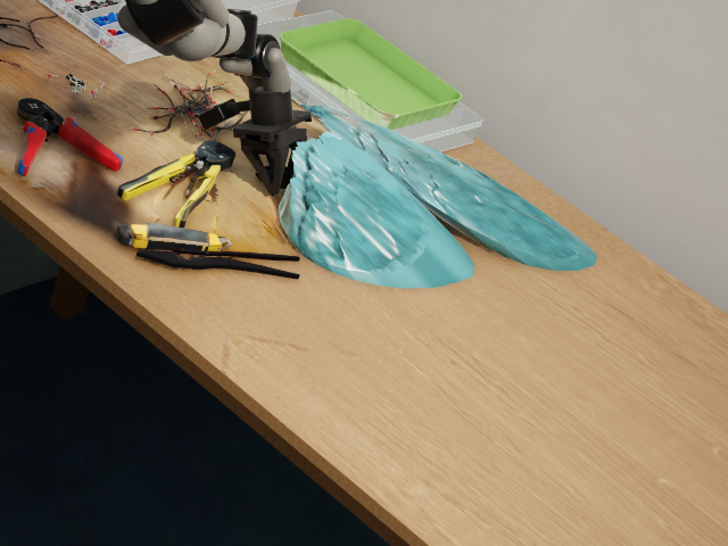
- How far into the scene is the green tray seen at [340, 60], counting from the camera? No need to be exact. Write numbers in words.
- Ten feet.
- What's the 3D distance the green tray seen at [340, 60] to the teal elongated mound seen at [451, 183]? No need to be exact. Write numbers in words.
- One foot.
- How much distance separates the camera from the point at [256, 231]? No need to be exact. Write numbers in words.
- Nine feet.
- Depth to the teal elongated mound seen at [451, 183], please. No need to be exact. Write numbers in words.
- Ten feet.
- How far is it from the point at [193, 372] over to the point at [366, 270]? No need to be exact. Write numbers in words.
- One foot.
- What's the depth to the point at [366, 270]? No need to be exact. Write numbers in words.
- Nine feet.
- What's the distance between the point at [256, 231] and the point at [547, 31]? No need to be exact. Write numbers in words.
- Two feet.
